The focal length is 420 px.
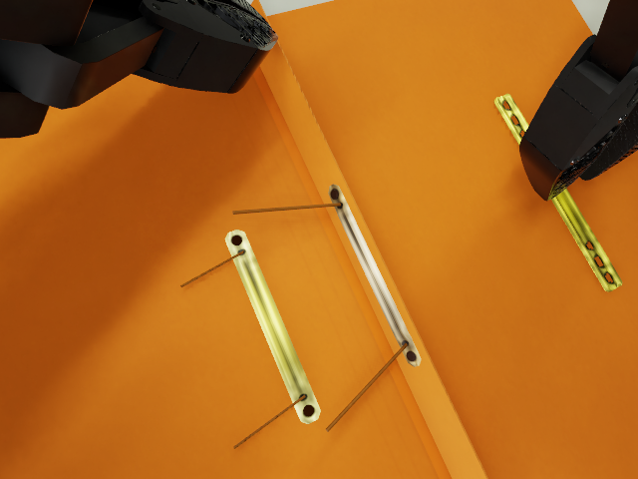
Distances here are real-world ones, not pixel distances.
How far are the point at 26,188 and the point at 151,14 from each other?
0.119m

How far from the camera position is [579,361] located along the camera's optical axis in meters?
0.231

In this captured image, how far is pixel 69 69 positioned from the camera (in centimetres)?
11.6

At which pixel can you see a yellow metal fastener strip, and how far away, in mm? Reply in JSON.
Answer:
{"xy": [574, 225], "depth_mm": 251}

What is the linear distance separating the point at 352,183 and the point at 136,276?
12.2 cm

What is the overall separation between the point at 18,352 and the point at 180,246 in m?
0.082

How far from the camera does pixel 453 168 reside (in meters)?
0.251

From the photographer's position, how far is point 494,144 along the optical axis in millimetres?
260

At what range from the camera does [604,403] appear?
22.7 centimetres

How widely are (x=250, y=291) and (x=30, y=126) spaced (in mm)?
114

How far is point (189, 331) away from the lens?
0.206 meters

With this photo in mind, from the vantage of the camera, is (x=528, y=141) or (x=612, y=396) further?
(x=612, y=396)

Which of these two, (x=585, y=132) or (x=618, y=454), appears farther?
(x=618, y=454)

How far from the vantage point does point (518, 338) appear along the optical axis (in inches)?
9.03

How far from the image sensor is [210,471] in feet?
0.631

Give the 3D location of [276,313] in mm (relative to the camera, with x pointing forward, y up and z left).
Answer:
(212, -37, 21)

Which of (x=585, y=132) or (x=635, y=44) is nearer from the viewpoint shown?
(x=635, y=44)

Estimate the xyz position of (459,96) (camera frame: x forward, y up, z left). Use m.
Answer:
(0.265, 0.090, -0.089)
